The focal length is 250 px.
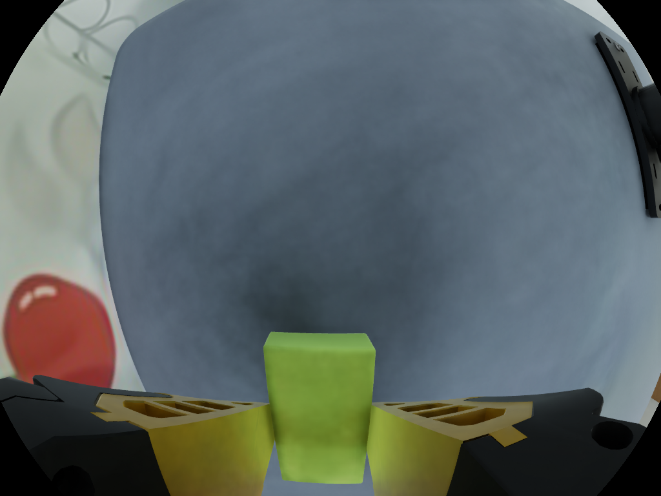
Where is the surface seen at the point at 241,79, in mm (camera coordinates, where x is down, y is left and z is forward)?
(-100, 53, 119)

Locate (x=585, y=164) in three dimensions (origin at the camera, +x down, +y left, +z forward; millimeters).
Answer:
(-59, -180, 103)

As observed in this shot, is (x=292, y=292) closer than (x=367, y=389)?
No

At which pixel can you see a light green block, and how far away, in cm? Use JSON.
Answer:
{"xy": [340, 394], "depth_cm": 6.3}

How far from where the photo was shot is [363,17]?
0.110 meters

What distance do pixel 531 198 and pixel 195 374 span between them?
23.4cm

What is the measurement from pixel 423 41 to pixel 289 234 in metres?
0.142

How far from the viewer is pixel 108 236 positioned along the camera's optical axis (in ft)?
0.436

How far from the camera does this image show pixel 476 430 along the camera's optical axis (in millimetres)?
22

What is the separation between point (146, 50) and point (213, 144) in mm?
138

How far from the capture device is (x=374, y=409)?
0.061m

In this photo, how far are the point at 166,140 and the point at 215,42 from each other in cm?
7.7

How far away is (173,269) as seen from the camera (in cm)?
12.9

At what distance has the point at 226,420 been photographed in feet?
0.127

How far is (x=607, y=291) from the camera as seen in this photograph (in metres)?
0.107

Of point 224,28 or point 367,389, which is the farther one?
point 224,28

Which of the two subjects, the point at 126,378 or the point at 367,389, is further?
the point at 126,378

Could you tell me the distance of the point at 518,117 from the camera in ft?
0.352
